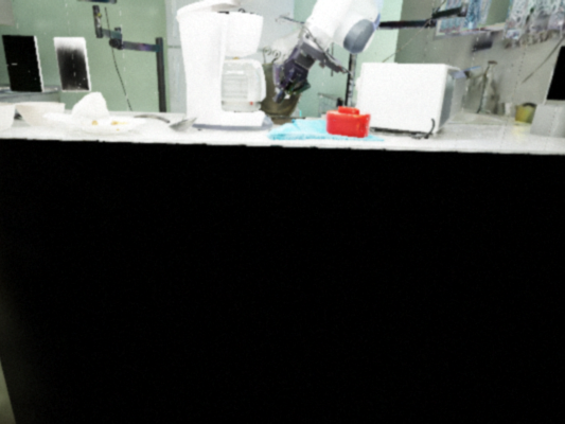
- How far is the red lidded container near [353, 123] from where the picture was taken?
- The red lidded container near [353, 123] sits about 1.027 meters away.
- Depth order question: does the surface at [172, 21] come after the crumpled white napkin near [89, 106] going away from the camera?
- yes
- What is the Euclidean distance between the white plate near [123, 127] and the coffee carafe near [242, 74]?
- approx 0.348 meters
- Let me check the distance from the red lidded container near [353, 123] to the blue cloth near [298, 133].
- About 0.155 meters.
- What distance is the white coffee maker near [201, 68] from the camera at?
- Around 1.004 meters.
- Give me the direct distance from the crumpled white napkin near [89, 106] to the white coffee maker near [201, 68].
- Roughly 0.322 meters in a straight line.
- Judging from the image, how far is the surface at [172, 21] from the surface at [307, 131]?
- Around 1.937 meters, point to point.
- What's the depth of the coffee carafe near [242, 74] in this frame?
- About 1.044 meters.
